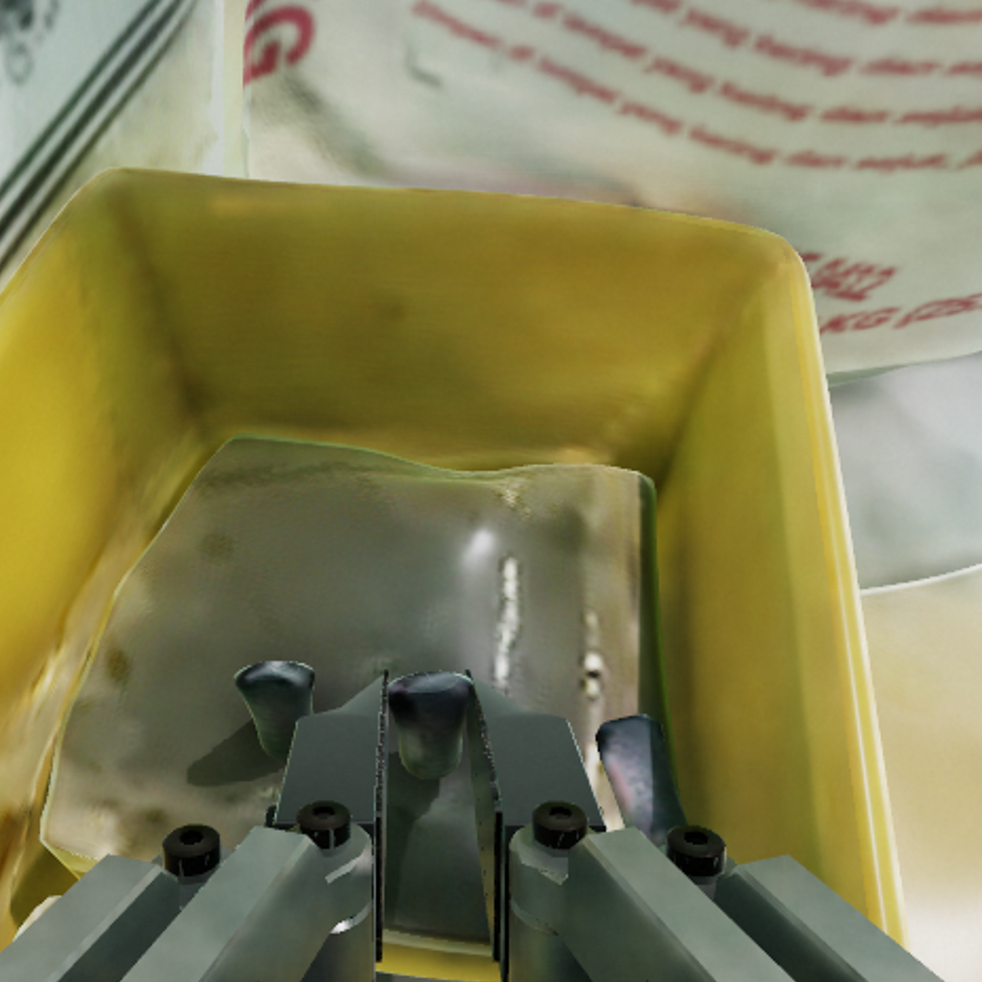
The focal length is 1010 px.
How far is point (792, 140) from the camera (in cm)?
20.3
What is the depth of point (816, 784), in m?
0.137
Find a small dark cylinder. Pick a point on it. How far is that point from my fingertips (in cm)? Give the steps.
Where the fingertips would meet: pixel (426, 681), depth ≈ 17.1 cm
Small dark cylinder: pixel (419, 721), depth ≈ 15.8 cm
Forward = object depth - fingertip depth = 15.8 - 17.1 = -1.3 cm
Right of the fingertips ≈ -0.1 cm
Down from the fingertips ≈ 0.3 cm
Total distance = √(forward² + right² + down²) = √((-1.3)² + (-0.1)² + 0.3²) = 1.3 cm
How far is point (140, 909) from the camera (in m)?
0.084
